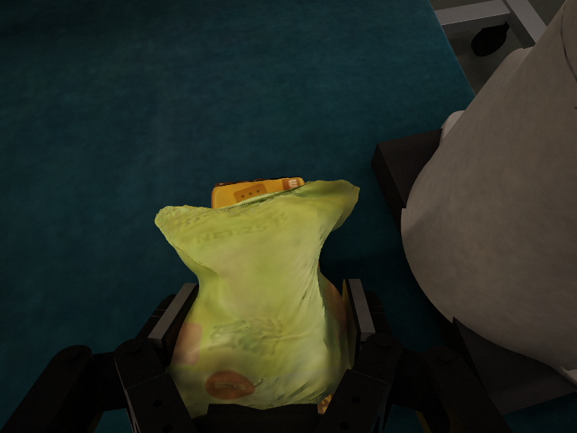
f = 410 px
i need the depth for the spot at x=467, y=271
Reply in plain English.
=> 20.4 cm from the camera.
how far apart the spot at x=212, y=363 and the spot at x=400, y=286
Reply in plain English.
=> roughly 15.4 cm
What depth would a depth sensor at the camera report for the spot at x=212, y=363? Reply in plain English.
=> Estimated at 14.5 cm.
